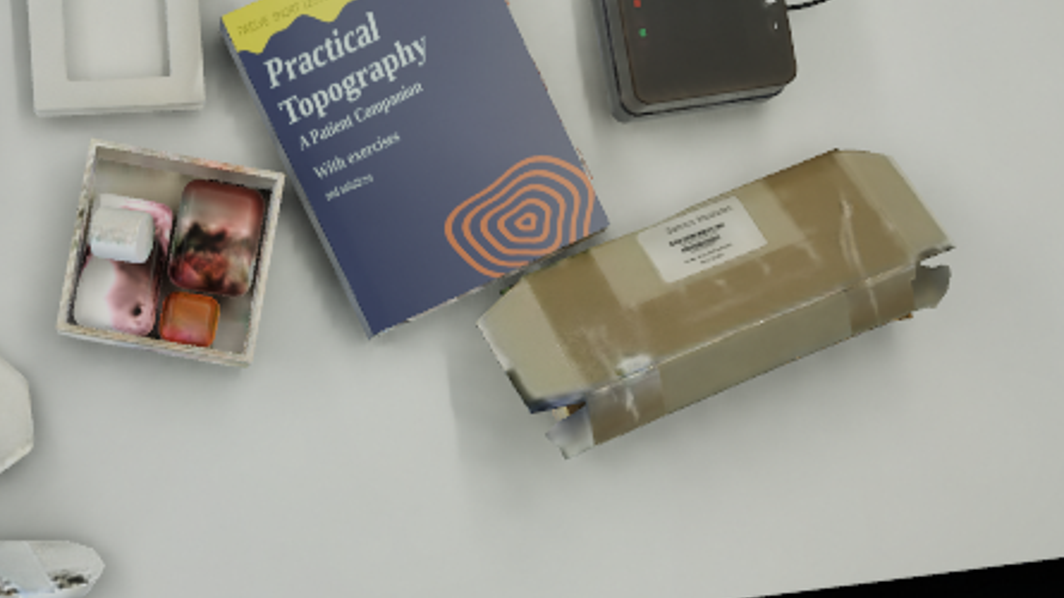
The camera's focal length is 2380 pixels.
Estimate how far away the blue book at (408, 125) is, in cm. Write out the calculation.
Actual span ≈ 18.4 cm
Edges: (292, 181), (535, 65)
Apparent span = √((535 − 292)² + (181 − 65)²) = 269 px
Distance from the camera = focal length × actual span ÷ apparent span = 2380 × 18.4 ÷ 269 = 162.8 cm
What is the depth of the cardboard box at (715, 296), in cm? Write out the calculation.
Actual span ≈ 31.5 cm
Edges: (509, 382), (931, 208)
Apparent span = √((931 − 509)² + (382 − 208)²) = 456 px
Distance from the camera = focal length × actual span ÷ apparent span = 2380 × 31.5 ÷ 456 = 164.4 cm
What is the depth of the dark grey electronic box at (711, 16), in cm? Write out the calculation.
Actual span ≈ 13.2 cm
Edges: (597, 36), (786, 4)
Apparent span = √((786 − 597)² + (36 − 4)²) = 192 px
Distance from the camera = focal length × actual span ÷ apparent span = 2380 × 13.2 ÷ 192 = 163.6 cm
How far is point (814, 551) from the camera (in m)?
1.675
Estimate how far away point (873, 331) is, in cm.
169.3
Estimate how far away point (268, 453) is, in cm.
162.8
